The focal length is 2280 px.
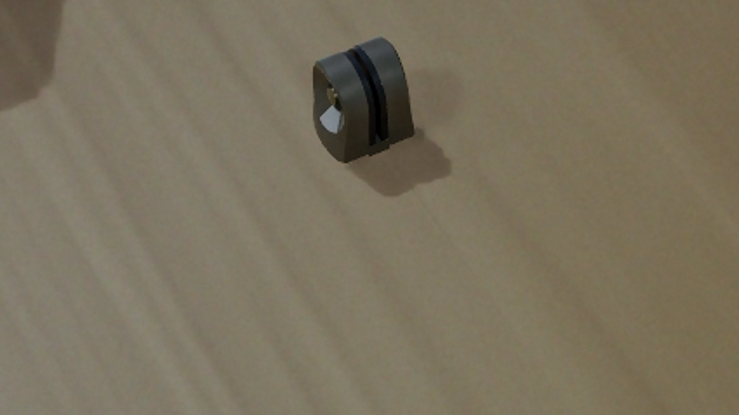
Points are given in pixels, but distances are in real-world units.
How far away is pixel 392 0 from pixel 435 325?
20.7cm

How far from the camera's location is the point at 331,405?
98.4cm

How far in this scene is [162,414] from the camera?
38.78 inches

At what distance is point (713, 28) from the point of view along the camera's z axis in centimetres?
112.6

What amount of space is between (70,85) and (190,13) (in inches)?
2.91

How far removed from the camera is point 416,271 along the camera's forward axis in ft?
3.378

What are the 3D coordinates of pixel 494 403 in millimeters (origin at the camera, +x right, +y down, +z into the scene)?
(54, 84, 980)

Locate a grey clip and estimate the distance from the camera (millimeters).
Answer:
[366, 87], 1047 millimeters

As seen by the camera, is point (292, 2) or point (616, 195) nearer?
point (616, 195)

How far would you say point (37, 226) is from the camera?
41.64 inches

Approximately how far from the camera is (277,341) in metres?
1.008

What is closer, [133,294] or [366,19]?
[133,294]

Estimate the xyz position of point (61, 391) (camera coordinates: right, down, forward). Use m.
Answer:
(-0.134, 0.080, 0.995)

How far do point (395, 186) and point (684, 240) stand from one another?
136mm

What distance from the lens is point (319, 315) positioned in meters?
1.016

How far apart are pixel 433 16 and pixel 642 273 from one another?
0.191m

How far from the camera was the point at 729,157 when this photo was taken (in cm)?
107.0

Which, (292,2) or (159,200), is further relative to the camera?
(292,2)
